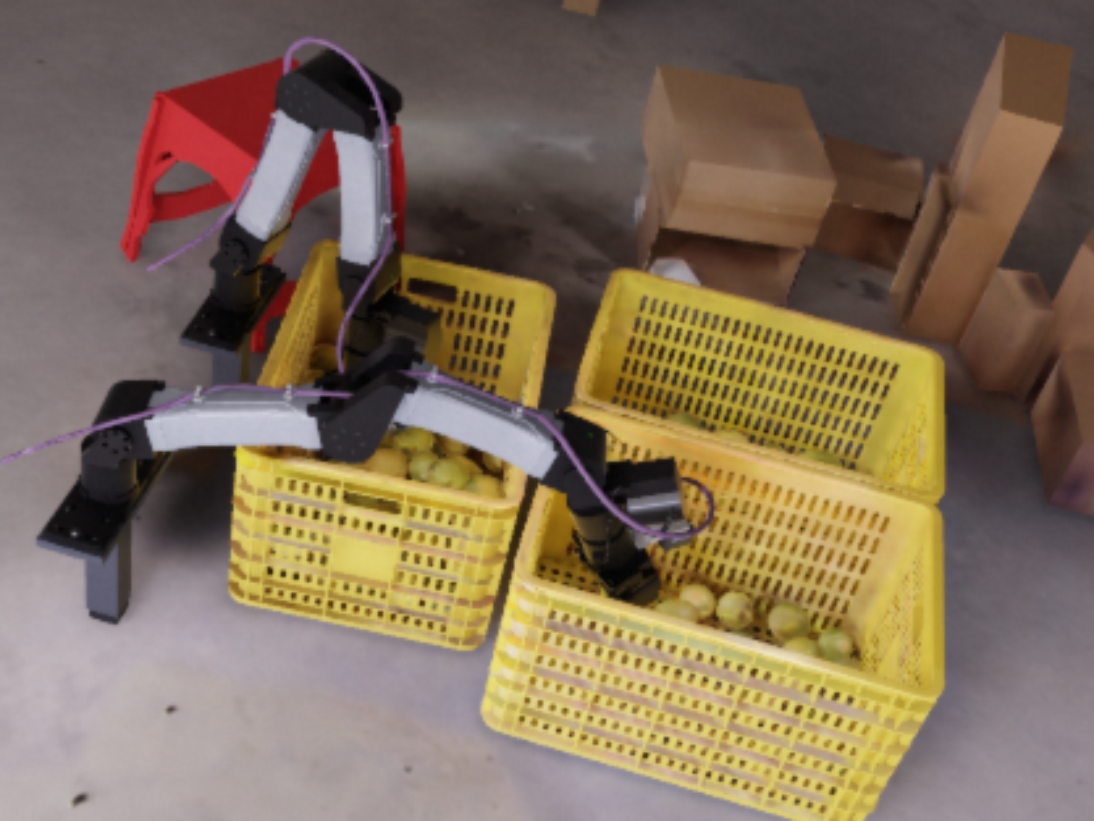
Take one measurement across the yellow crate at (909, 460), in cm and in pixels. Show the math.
Real size ~ 49.2 cm
Opposite edges: (590, 332), (944, 429)
Apparent size = sqrt((944 - 590)**2 + (429 - 332)**2) = 367 px
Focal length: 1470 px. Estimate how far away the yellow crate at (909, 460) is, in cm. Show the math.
Depth = focal length * real size / apparent size = 1470 * 49.2 / 367 = 197.1 cm
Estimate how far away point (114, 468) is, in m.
1.648
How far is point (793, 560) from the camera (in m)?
1.939
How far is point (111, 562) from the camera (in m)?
1.774
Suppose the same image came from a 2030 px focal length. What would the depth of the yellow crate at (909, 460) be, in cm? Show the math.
Depth = focal length * real size / apparent size = 2030 * 49.2 / 367 = 272.1 cm
